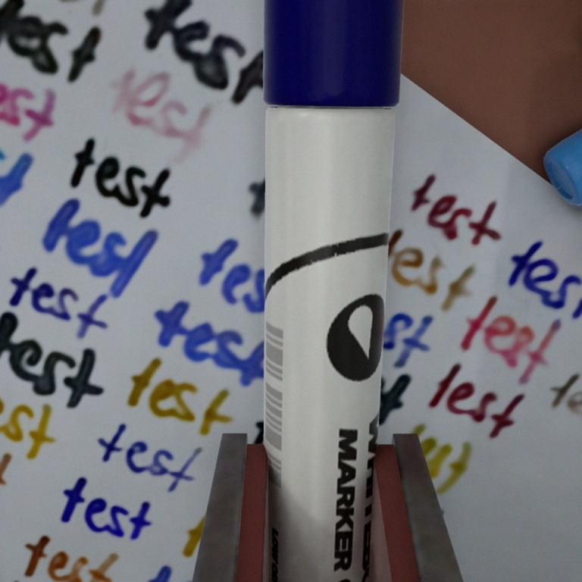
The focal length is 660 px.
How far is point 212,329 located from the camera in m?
0.131

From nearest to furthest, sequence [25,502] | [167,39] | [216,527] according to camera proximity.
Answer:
1. [216,527]
2. [167,39]
3. [25,502]

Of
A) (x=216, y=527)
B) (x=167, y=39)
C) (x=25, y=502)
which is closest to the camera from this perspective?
(x=216, y=527)

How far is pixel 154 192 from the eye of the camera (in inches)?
4.89

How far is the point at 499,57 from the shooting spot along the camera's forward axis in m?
0.122

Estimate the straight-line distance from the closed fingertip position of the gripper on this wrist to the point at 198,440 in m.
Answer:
0.044

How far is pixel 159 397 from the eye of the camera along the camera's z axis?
0.439 feet

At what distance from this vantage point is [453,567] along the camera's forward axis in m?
0.074

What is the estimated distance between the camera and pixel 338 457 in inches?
3.34

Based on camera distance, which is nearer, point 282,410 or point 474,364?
point 282,410

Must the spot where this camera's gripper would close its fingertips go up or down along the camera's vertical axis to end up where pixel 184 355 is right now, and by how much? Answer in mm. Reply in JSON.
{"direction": "up", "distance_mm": 18}

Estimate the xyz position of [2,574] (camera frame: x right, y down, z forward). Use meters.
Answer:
(-0.062, 0.061, 0.142)

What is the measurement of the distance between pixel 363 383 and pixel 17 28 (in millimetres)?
89

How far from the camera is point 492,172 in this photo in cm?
12.4

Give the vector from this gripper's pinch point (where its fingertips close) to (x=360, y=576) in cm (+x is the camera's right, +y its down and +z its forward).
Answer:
(0.6, 0.9, -0.5)

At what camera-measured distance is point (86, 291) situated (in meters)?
0.128

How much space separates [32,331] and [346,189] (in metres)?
0.082

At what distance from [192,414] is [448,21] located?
90mm

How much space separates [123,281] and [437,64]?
0.072 metres

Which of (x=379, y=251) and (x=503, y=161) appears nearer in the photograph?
(x=379, y=251)

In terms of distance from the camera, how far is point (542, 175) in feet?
0.416

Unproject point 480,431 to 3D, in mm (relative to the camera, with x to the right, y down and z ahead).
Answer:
(39, 29, 137)

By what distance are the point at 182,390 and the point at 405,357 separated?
0.046 m

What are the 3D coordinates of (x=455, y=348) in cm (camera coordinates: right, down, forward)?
(3.3, 1.2, 13.2)

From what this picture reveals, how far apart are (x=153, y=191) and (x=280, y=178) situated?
53 millimetres

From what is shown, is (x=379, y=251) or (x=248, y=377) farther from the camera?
(x=248, y=377)

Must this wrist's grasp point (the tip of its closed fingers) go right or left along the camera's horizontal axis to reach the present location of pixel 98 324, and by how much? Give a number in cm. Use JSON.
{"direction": "left", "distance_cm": 4.2}
